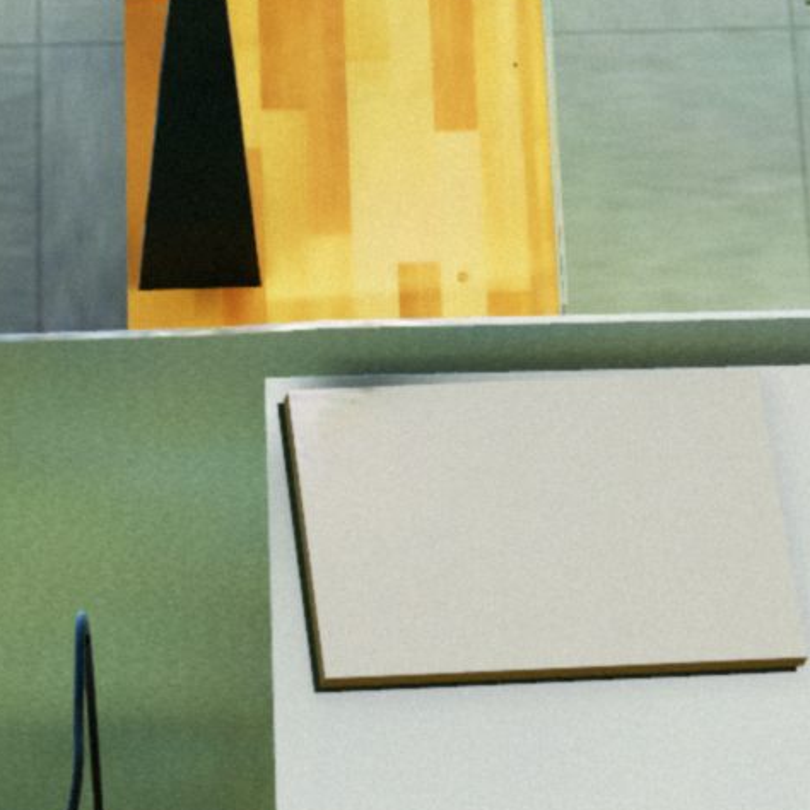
What's the real length of the thin rectangular slab at (631,496), longest dimension (m)? No need to be exact. -> ~0.3 m.
